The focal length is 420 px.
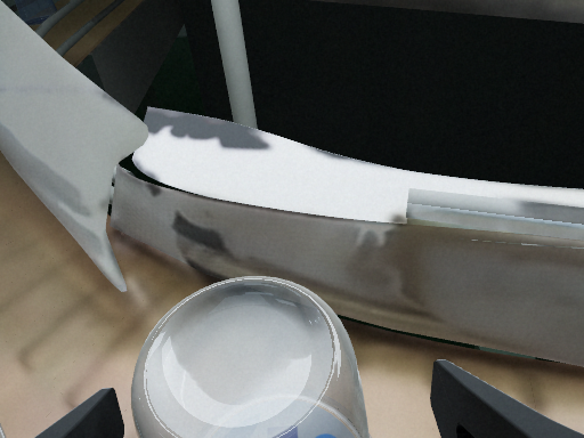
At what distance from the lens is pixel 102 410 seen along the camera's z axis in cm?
9.2

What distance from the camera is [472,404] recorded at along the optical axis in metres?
0.08

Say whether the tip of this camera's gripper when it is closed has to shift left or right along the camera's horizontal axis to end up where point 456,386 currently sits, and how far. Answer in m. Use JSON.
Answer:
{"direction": "right", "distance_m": 0.039}

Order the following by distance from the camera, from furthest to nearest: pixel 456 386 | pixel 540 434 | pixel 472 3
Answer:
pixel 456 386 > pixel 540 434 > pixel 472 3

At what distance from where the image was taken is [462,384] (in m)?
0.09

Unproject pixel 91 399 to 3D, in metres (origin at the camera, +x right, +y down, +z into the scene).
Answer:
(-0.044, 0.040, 0.092)

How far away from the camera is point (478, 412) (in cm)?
8.1

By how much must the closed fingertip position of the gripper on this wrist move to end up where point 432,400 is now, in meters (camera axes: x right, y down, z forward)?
(0.039, 0.002, 0.002)

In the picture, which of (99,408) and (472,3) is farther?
(99,408)

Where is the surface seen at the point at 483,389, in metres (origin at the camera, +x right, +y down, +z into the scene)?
(0.038, 0.034, 0.084)

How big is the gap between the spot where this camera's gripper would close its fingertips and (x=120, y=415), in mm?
39

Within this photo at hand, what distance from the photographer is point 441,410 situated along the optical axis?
0.328ft

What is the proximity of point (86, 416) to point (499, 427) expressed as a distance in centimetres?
7.9

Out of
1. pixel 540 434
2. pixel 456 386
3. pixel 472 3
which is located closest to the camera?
pixel 472 3

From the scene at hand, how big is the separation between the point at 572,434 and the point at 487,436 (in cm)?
1.6

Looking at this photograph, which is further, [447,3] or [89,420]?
[89,420]

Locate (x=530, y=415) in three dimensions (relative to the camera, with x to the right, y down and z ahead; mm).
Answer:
(41, 34, 72)

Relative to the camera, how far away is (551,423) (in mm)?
69

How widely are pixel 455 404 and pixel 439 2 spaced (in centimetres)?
8.4

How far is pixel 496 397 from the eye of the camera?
3.15 inches

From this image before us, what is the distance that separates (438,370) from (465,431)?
1.4 cm

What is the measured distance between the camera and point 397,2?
38mm

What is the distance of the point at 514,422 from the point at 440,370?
0.03m

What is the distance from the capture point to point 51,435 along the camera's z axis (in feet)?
0.25
